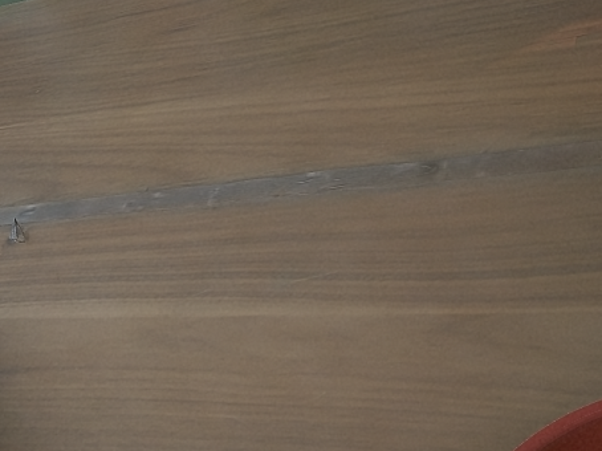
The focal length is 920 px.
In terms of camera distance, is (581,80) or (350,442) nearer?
(350,442)

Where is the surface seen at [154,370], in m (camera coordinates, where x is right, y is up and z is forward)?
(-0.076, -0.075, 0.470)

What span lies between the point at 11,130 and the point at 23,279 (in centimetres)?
16.8

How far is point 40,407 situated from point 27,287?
0.319 feet

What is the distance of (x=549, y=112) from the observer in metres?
0.48

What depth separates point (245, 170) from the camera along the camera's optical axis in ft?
1.79

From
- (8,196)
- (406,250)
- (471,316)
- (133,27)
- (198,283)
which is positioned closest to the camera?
(471,316)

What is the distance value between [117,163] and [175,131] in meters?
0.04

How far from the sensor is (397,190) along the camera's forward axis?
485 millimetres

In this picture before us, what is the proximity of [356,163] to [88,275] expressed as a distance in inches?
6.76

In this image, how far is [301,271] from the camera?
474mm

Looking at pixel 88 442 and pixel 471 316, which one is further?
pixel 88 442

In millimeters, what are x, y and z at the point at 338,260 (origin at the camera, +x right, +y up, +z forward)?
(19, -18, 469)

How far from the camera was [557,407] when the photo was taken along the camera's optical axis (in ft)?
1.21

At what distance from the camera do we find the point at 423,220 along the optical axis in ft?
1.52

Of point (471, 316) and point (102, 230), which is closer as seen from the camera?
point (471, 316)

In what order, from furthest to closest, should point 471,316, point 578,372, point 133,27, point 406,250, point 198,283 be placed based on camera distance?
point 133,27 > point 198,283 > point 406,250 > point 471,316 > point 578,372

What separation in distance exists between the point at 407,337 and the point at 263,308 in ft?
0.28

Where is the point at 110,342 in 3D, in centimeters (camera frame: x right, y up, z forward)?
(-10.3, -6.4, 49.6)

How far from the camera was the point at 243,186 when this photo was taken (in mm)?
537

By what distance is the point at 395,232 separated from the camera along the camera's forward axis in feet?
1.53

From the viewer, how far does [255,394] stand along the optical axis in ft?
1.42

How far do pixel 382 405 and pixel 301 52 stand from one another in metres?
0.28
